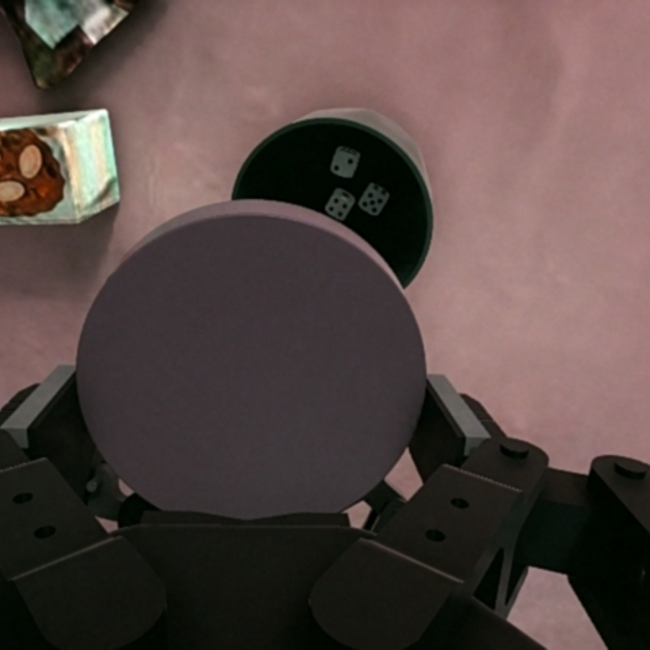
measured fingertip distance to the white die located at (x=339, y=209): 5.6 inches
